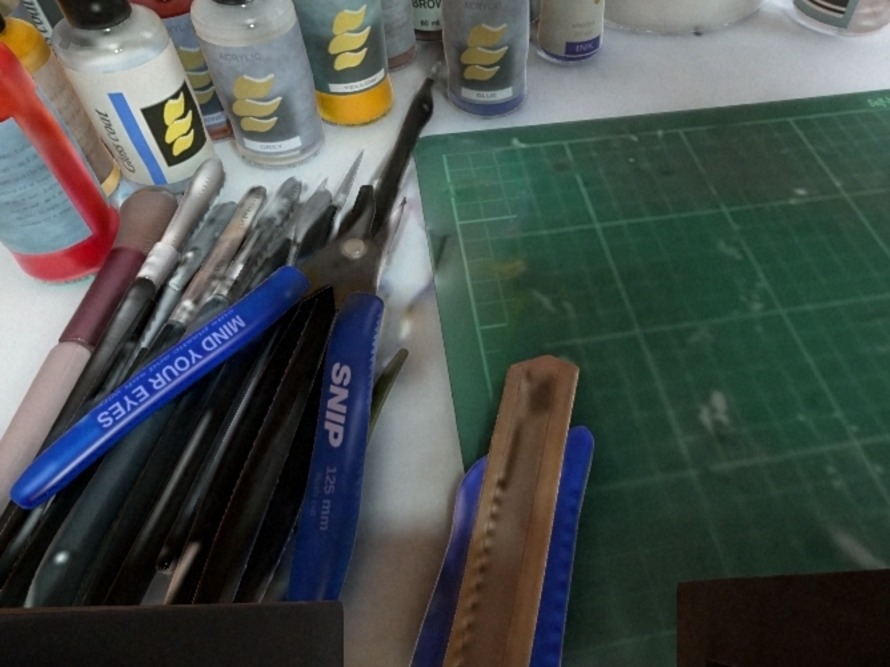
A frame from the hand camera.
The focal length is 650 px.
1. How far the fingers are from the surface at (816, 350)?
Measured from the fingertips, the surface at (816, 350) is 149 mm away.
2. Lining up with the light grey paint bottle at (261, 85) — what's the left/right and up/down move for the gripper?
For a straight-on approach to the light grey paint bottle at (261, 85), shift the end effector 87 mm left and 135 mm up.
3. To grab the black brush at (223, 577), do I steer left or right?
The black brush at (223, 577) lies to the gripper's left.
